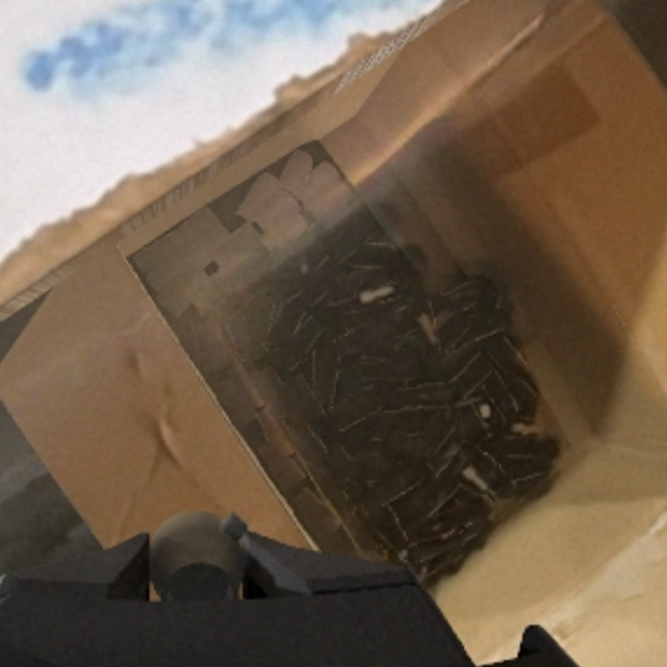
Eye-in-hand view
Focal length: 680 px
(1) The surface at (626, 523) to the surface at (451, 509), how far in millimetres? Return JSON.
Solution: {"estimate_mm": 174}
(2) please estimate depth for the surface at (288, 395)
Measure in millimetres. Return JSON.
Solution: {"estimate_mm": 591}
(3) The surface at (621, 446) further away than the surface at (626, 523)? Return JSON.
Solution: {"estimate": true}
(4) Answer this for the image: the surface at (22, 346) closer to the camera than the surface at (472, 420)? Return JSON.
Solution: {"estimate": true}
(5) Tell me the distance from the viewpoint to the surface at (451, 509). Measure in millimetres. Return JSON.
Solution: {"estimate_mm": 640}
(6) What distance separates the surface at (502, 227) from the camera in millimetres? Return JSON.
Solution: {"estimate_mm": 561}
